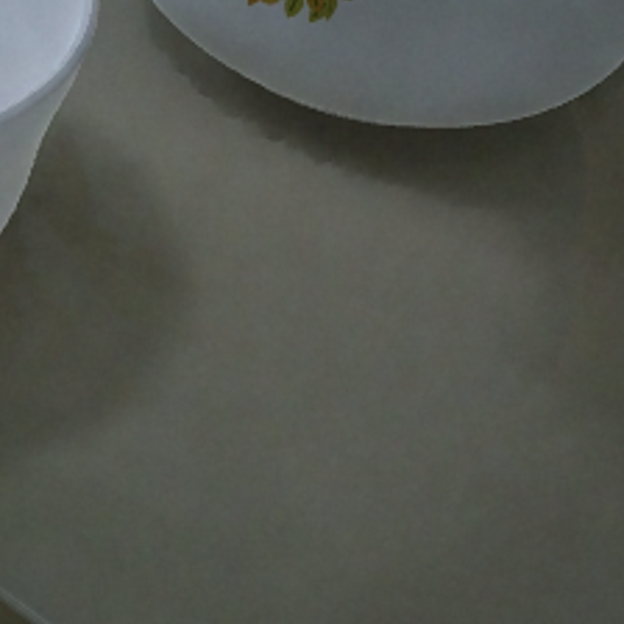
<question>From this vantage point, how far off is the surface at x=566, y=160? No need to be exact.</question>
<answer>60 centimeters</answer>
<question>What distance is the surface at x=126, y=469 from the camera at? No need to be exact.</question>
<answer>49 centimeters</answer>
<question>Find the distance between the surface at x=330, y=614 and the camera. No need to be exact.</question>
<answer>47 centimeters</answer>
